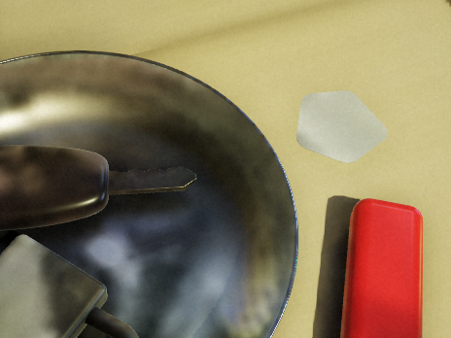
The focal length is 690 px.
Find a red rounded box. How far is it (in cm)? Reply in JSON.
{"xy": [385, 309], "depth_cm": 19.1}
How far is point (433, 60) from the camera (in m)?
0.273
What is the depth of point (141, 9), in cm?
24.4
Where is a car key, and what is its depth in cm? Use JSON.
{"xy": [46, 197], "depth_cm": 20.3}
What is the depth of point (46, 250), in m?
0.195
